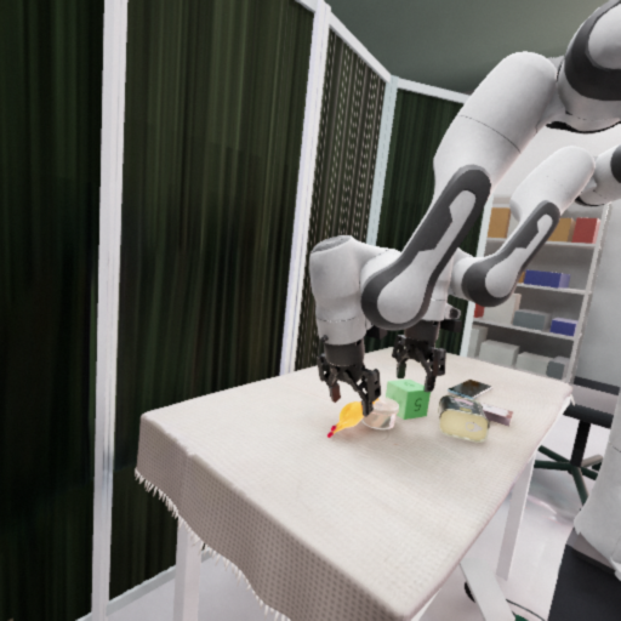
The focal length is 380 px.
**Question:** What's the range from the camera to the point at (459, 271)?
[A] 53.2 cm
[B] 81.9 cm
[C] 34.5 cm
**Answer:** B

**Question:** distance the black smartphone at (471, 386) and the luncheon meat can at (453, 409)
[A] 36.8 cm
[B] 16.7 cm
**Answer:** A

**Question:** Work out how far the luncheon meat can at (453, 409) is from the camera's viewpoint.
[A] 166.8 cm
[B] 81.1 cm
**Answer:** B

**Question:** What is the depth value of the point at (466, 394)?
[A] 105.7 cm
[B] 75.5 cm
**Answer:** A

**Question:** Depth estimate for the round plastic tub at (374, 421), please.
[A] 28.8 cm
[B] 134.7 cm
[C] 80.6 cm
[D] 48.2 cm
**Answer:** C

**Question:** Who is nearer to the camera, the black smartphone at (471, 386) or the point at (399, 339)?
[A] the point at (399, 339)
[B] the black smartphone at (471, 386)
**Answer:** A

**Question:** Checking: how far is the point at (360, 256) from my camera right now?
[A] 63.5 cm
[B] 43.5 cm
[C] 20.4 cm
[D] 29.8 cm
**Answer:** A

